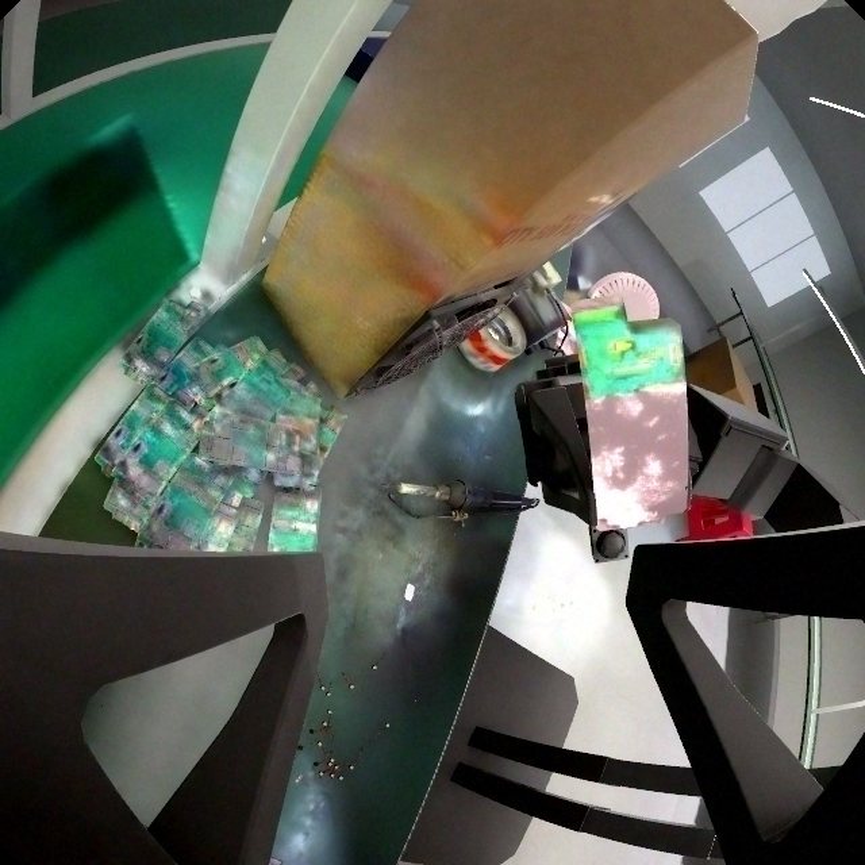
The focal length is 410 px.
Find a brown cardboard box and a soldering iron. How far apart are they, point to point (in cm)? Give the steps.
Brown cardboard box: pixel (475, 93), depth ≈ 16.3 cm
Soldering iron: pixel (453, 496), depth ≈ 38.2 cm
Gap in the image plane ≈ 23.7 cm
Depth gap = 38.2 - 16.3 = 21.9 cm
Total distance = √(gap in the image plane² + depth gap²) = √(23.7² + 21.9²) = 32.3 cm
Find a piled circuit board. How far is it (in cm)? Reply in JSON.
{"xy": [184, 516], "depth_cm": 25.0}
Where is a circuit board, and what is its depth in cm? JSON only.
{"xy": [639, 419], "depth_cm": 13.8}
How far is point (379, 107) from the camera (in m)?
0.195
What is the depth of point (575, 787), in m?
1.101
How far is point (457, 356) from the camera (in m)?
0.489
